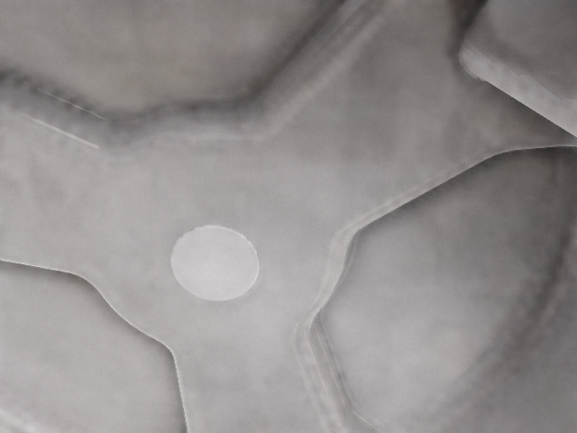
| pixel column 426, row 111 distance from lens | 14.7 cm. |
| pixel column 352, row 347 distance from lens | 19.9 cm. |
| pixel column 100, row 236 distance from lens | 16.4 cm. |
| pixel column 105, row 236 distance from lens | 16.4 cm. |
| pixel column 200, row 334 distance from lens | 17.9 cm. |
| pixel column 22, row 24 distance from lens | 15.1 cm. |
